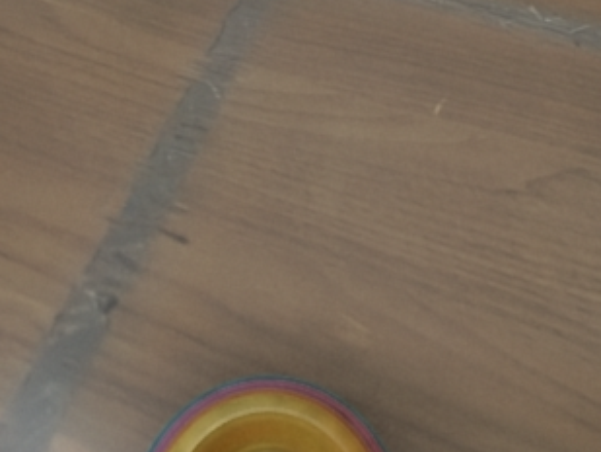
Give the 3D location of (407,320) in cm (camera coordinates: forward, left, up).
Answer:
(25.1, -3.9, -3.4)

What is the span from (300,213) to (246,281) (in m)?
0.036

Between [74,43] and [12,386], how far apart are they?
6.02 inches

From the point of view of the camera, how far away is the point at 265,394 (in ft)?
0.583

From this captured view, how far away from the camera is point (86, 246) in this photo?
10.11 inches

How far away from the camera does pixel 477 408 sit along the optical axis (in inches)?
9.43

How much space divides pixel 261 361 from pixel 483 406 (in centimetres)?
7.9

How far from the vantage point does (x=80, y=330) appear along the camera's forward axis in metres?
0.244

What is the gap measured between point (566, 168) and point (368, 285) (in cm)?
10.1

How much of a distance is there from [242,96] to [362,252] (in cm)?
8.8

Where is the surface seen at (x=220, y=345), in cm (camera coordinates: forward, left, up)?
(24.4, 2.9, -4.2)

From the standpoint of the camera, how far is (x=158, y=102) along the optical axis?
0.285 m

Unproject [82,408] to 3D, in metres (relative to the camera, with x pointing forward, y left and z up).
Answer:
(0.234, 0.075, -0.062)

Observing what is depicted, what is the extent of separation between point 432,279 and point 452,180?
4.5 cm

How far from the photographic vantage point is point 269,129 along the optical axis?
11.08 inches

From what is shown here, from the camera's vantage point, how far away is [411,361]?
0.245m

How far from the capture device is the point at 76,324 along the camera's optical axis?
0.803ft

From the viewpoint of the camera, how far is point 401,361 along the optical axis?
0.803 ft
